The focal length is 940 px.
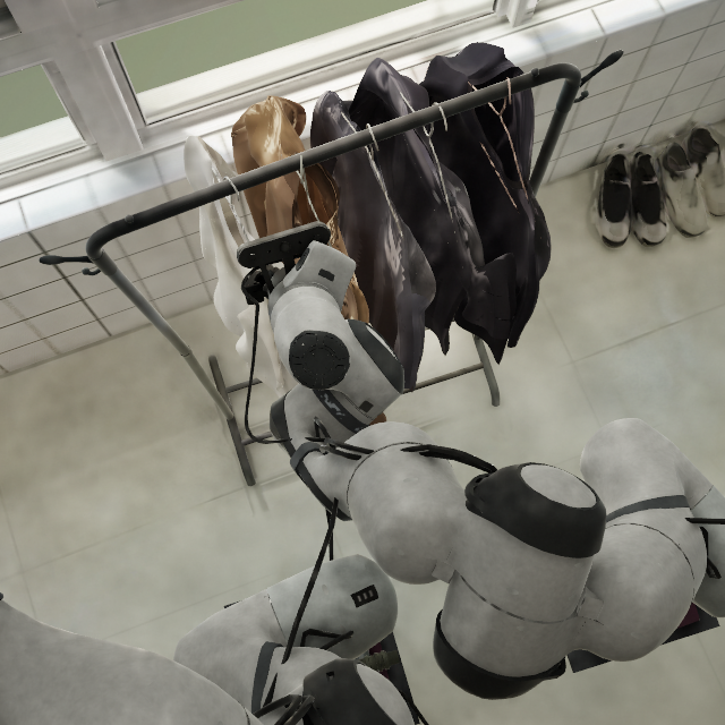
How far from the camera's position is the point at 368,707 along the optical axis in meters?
0.668

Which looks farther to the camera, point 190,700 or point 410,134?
point 410,134

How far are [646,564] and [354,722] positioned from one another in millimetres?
320

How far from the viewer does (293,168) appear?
1.364m

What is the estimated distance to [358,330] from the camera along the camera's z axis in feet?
3.646

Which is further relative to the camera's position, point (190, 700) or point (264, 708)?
point (264, 708)

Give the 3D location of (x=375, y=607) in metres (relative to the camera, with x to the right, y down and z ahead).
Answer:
(0.014, 0.261, 0.998)

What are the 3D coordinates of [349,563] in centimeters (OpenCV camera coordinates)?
(-1.4, 22.0, 102.5)

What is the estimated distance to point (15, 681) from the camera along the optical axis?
22.61 inches

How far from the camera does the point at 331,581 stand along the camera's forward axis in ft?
3.295

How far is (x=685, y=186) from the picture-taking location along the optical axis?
2.704 m

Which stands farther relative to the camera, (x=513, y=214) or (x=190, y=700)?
(x=513, y=214)

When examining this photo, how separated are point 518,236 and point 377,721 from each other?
1093 millimetres

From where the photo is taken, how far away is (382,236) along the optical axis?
1.604m

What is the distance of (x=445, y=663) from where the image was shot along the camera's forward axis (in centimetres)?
82.9

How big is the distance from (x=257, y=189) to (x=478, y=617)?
4.262 feet

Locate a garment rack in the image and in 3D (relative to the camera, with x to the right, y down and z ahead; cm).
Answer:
[108, 264], at (-38.8, -14.9, 142.9)

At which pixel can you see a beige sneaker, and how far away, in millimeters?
(691, 204), 2712 millimeters

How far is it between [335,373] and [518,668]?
0.391m
